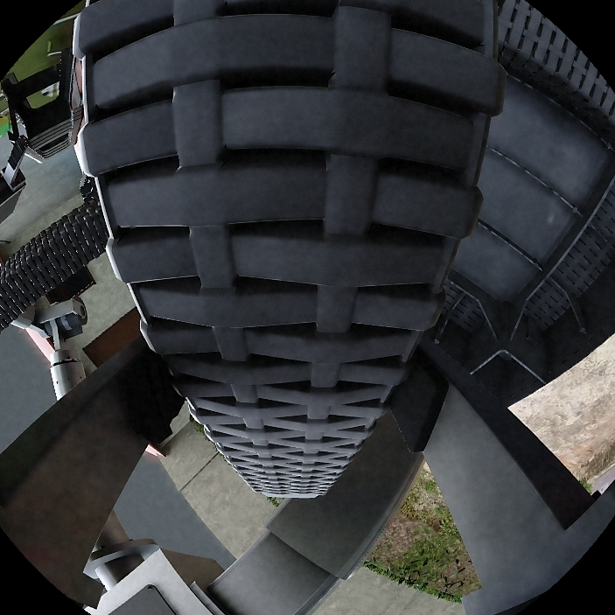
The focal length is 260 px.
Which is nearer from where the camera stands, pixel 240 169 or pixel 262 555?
pixel 240 169

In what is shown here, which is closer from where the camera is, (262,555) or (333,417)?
(333,417)

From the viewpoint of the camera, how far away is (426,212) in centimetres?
2.8

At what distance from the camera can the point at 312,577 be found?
0.672 ft

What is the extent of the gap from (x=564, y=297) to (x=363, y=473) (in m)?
0.338

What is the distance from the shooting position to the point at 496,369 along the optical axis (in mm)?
241

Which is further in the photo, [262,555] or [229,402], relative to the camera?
[262,555]

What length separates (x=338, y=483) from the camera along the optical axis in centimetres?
31.3

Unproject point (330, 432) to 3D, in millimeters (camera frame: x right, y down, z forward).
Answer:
(7, 39, 75)

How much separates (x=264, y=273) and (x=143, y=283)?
0.85 inches

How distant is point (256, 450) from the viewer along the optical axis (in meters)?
0.084

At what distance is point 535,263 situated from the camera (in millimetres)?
170

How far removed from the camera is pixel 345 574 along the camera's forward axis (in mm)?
200

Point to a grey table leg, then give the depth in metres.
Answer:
(294, 194), 0.028 metres

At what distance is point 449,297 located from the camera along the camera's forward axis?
26.3 centimetres

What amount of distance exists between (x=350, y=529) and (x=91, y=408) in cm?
36.6

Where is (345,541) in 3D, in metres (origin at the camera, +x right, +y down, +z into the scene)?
(0.051, 0.304, 0.237)
